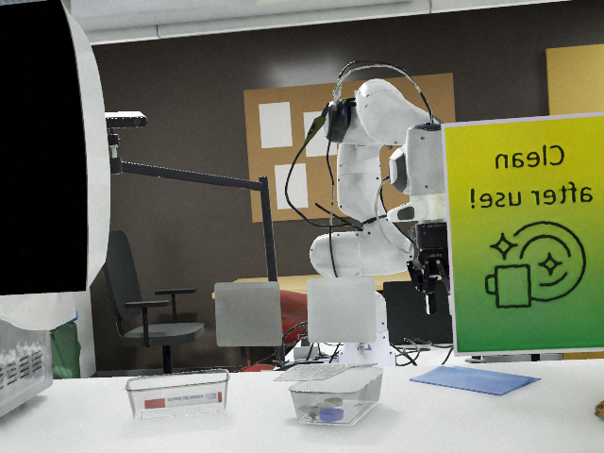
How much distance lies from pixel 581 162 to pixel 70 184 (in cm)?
66.1

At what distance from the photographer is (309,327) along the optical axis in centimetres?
101.1

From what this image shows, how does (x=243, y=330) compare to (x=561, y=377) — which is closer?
(x=243, y=330)

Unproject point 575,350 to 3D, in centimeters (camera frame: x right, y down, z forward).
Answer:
(34.2, 15.5, 97.3)

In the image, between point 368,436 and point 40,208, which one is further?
point 368,436

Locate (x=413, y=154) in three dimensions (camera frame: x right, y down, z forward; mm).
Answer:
(203, -131, 1411)

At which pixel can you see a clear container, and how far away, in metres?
(193, 401), 1.301 metres

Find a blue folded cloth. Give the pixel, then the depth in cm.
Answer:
[480,384], 137.4 cm

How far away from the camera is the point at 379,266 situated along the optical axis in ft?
6.207

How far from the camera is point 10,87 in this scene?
3.433ft

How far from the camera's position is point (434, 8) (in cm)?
123.5

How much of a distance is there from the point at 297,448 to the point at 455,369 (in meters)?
0.490

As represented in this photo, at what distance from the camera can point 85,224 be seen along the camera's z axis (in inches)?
41.01

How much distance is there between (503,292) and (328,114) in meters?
0.938

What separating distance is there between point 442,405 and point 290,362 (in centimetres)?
104.6

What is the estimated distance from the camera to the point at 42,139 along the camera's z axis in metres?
1.044

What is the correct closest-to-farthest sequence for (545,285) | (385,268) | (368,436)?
1. (545,285)
2. (368,436)
3. (385,268)

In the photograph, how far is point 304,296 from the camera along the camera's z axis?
11.082 ft

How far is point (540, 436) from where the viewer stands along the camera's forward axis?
1086mm
